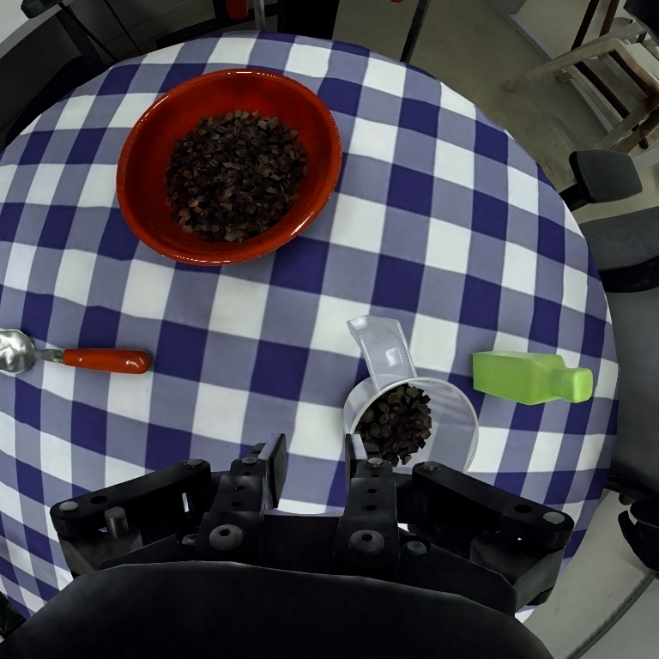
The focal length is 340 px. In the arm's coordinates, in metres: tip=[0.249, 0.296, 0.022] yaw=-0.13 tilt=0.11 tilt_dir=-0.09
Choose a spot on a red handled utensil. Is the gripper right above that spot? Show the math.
Red handled utensil: at (19, 356)
Spot straight below the gripper: (306, 406)
Gap right in the picture ≈ -0.281 m
Gap up in the picture ≈ 0.035 m
Picture right, in the arm's axes = (cos(yaw), sin(yaw)) = (cos(-0.13), sin(-0.13)) = (0.992, -0.130)
Picture up, in the arm's axes = (-sin(yaw), cos(yaw)) = (0.130, 0.992)
Move = gap right * picture right + gap up * picture up = -0.281 * (0.992, -0.130) + 0.035 * (0.130, 0.992) = (-0.274, 0.071) m
Target = tip + move = (0.249, 0.296) + (-0.274, 0.071) = (-0.025, 0.367) m
Distance to move = sqrt((-0.274)^2 + 0.071^2) = 0.283 m
Lined up (within 0.02 m)? 0.283 >= 0.02, so no
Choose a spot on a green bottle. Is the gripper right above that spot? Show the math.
Green bottle: at (522, 387)
Spot straight below the gripper: (306, 406)
Gap right in the picture ≈ 0.145 m
Gap up in the picture ≈ 0.020 m
Picture right, in the arm's axes = (cos(yaw), sin(yaw)) = (cos(-0.13), sin(-0.13)) = (0.992, -0.130)
Picture up, in the arm's axes = (-sin(yaw), cos(yaw)) = (0.130, 0.992)
Move = gap right * picture right + gap up * picture up = 0.145 * (0.992, -0.130) + 0.020 * (0.130, 0.992) = (0.146, 0.001) m
Target = tip + move = (0.249, 0.296) + (0.146, 0.001) = (0.395, 0.297) m
Distance to move = sqrt(0.146^2 + 0.001^2) = 0.146 m
Lined up (within 0.02 m)? 0.146 >= 0.02, so no
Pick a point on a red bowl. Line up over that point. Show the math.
Red bowl: at (244, 88)
Spot straight below the gripper: (306, 406)
Gap right in the picture ≈ -0.054 m
Gap up in the picture ≈ 0.254 m
Picture right, in the arm's axes = (cos(yaw), sin(yaw)) = (cos(-0.13), sin(-0.13)) = (0.992, -0.130)
Picture up, in the arm's axes = (-sin(yaw), cos(yaw)) = (0.130, 0.992)
Move = gap right * picture right + gap up * picture up = -0.054 * (0.992, -0.130) + 0.254 * (0.130, 0.992) = (-0.021, 0.259) m
Target = tip + move = (0.249, 0.296) + (-0.021, 0.259) = (0.228, 0.555) m
Distance to move = sqrt((-0.021)^2 + 0.259^2) = 0.260 m
Lined up to begin with (within 0.02 m)? 0.260 >= 0.02, so no
